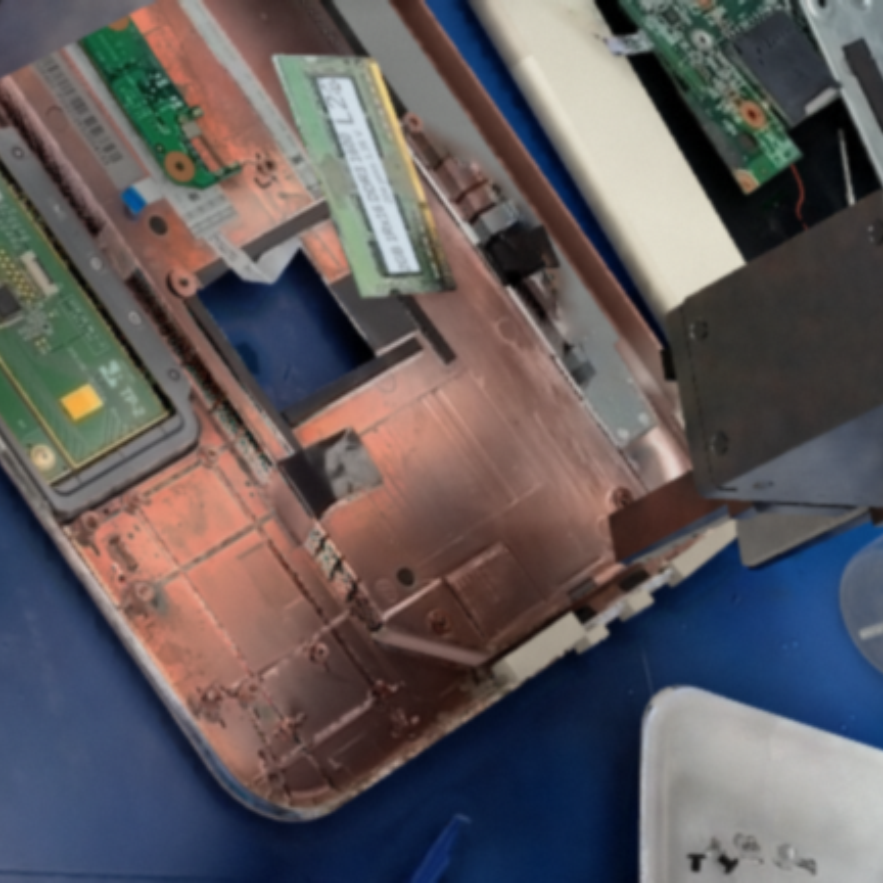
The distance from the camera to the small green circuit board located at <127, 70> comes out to one thousand one hundred six millimetres.
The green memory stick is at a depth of one thousand one hundred forty-one millimetres.
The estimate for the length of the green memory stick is sixty-seven millimetres.
